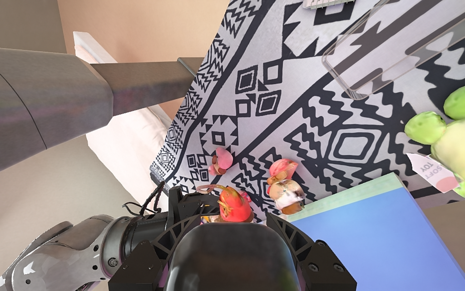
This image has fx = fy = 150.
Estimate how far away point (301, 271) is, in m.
0.100
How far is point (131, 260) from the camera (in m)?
0.099
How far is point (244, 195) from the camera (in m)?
0.559
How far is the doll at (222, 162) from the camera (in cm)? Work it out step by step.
Actual size ≈ 6.6 cm
Edges: (212, 159), (230, 166)
Size in pixels = √((230 − 212)² + (166 − 159)²) = 19 px
Distance = focal length × actual size / size in pixels = 150 × 6.6 / 19 = 52.1 cm
